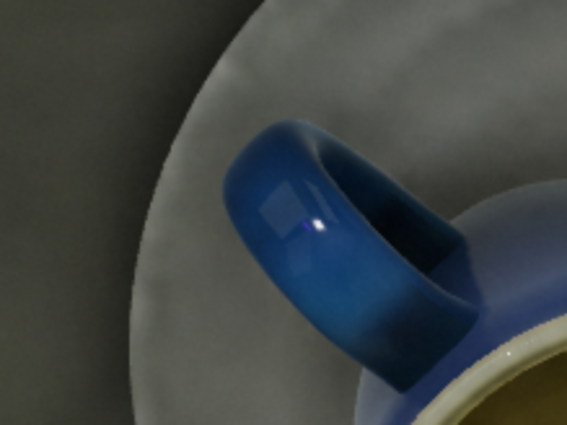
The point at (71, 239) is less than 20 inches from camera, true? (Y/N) Y
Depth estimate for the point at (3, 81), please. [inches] 8.8 inches
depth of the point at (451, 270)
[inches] 7.3 inches
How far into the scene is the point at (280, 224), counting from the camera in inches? 6.2 inches
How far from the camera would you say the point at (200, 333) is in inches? 8.6 inches
